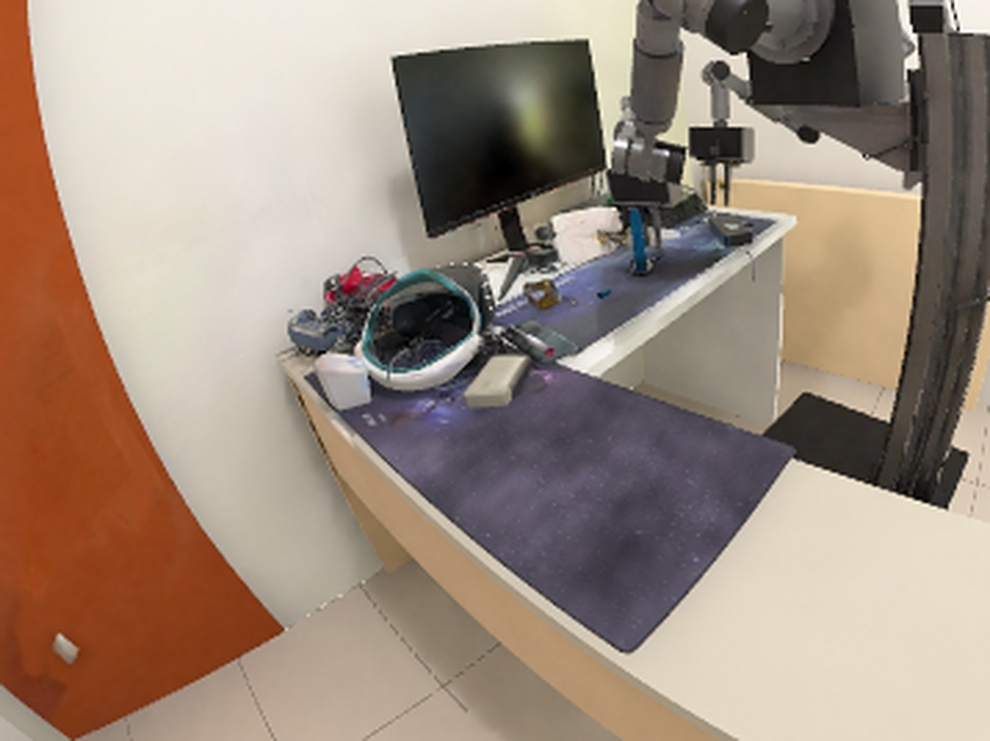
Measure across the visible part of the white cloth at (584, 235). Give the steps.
True size ≈ 17.8 cm
Edge pixels: (553, 241), (618, 230)
Size in pixels = sqrt((618 - 553)^2 + (241 - 230)^2) = 66 px
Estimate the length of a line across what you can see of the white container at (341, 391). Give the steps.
True size ≈ 9.1 cm
Edge pixels: (333, 354), (356, 406)
Size in pixels = sqrt((356 - 333)^2 + (406 - 354)^2) = 57 px
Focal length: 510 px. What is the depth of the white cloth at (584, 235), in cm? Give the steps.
Distance = focal length * true size / size in pixels = 510 * 17.8 / 66 = 137.5 cm
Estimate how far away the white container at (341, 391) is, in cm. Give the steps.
Distance = focal length * true size / size in pixels = 510 * 9.1 / 57 = 81.4 cm
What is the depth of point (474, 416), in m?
0.718
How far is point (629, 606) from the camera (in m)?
0.393
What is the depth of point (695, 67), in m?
1.808
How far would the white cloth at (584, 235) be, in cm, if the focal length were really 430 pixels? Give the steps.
Distance = focal length * true size / size in pixels = 430 * 17.8 / 66 = 116.0 cm
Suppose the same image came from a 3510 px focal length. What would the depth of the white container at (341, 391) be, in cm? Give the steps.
Distance = focal length * true size / size in pixels = 3510 * 9.1 / 57 = 560.4 cm
